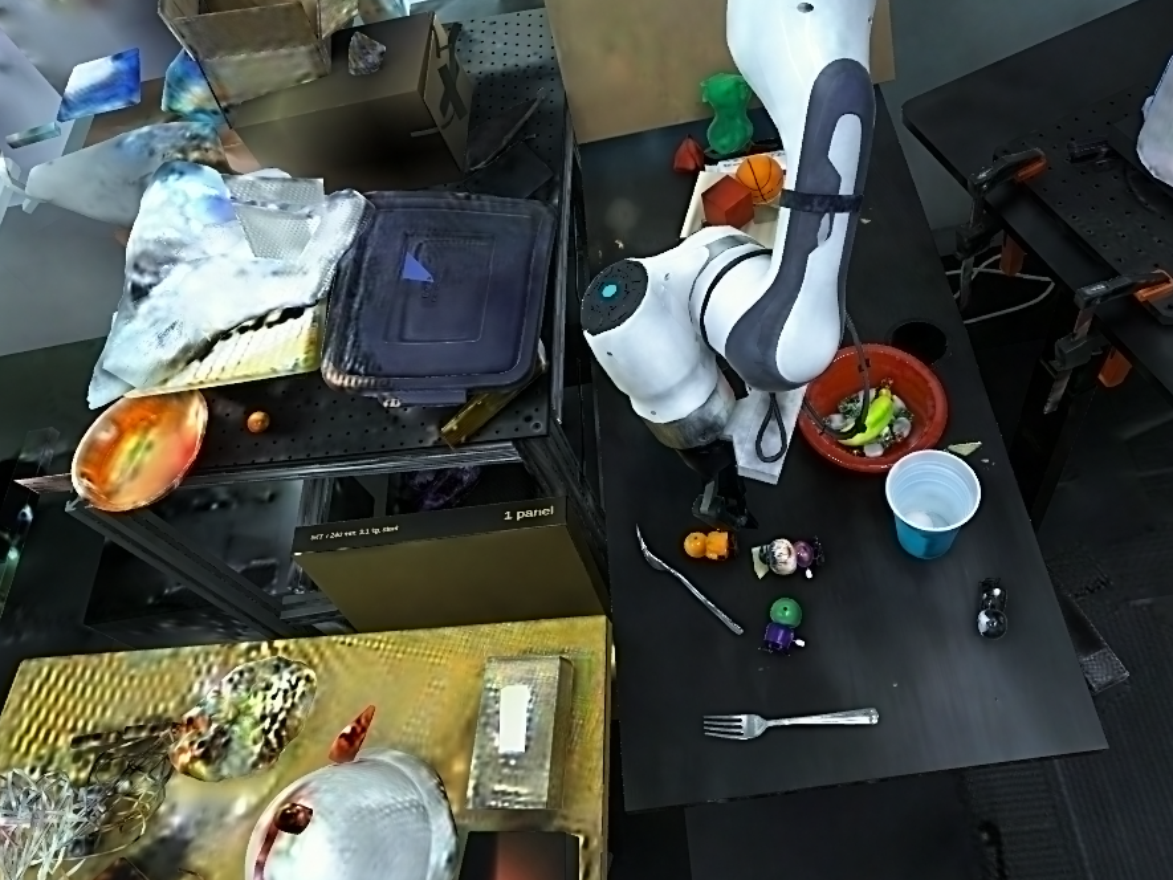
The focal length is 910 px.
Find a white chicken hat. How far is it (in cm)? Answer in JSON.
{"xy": [387, 858], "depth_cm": 80.3}
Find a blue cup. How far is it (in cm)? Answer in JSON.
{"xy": [933, 488], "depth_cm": 103.5}
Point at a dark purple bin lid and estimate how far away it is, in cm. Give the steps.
Pixel: (369, 338)
Edges: (332, 284), (543, 316)
Size in the image = √((543 - 332)² + (316 - 284)²) = 213 px
Actual size ≈ 28.2 cm
Distance from the camera = focal length · actual size / size in the image = 910 · 28.2 / 213 = 120.5 cm
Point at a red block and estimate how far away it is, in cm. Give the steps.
Pixel: (717, 198)
Edges: (707, 221), (749, 189)
Size in the image = √((749 - 707)² + (221 - 189)²) = 53 px
Actual size ≈ 7.1 cm
Distance from the camera = focal length · actual size / size in the image = 910 · 7.1 / 53 = 121.9 cm
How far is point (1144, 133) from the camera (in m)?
0.993
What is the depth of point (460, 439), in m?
1.134
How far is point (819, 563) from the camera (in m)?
1.046
